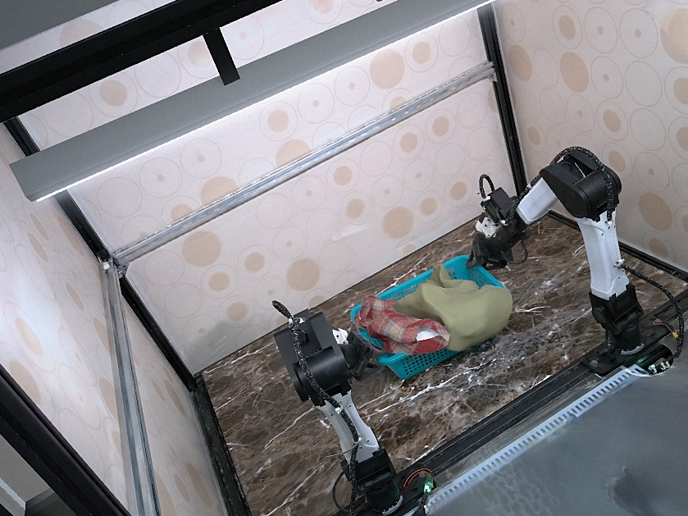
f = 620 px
Would you say the red plaid cloth located at 408,341 sits under 2 feet away from the camera?
1: No 2: Yes
1
Would you say the point at 32,194 sits under 3 feet away from the camera?
1: Yes 2: No
1
Would you say the olive green cloth located at 466,304 sits under 8 feet away from the camera?
1: Yes 2: No
1
Would you say the point at 120,336 sits under 2 feet away from the camera?
1: No 2: Yes
1
Would you say the point at 334,324 sits under 10 feet away from the camera?
1: No 2: Yes
2
Would you say the point at 287,87 sits under 0.9 feet away from the camera?
1: Yes 2: No
2
